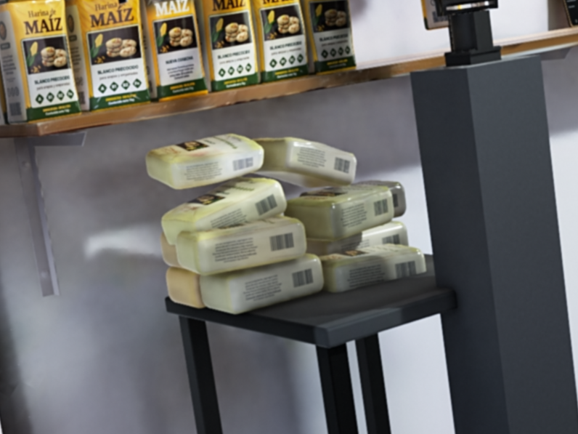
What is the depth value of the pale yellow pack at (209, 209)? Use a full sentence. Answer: The pale yellow pack at (209, 209) is at a depth of 207 cm.
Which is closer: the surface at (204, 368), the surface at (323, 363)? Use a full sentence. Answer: Comparing how far the surface at (204, 368) and the surface at (323, 363) are from the camera, the nearer is the surface at (323, 363).
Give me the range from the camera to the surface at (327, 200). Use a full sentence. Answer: The estimated depth of the surface at (327, 200) from the camera is 215 cm.
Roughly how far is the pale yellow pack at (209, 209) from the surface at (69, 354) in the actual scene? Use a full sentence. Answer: The estimated distance from the surface at (69, 354) to the pale yellow pack at (209, 209) is 45 cm.
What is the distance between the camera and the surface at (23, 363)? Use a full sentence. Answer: The surface at (23, 363) lies at roughly 229 cm from the camera.
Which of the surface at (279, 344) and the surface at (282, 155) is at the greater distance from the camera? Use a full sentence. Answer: When the surface at (279, 344) and the surface at (282, 155) are compared by camera distance, the farther is the surface at (279, 344).
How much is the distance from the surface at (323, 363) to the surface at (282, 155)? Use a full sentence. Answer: A string stretched from the surface at (323, 363) to the surface at (282, 155) would measure 40 cm.
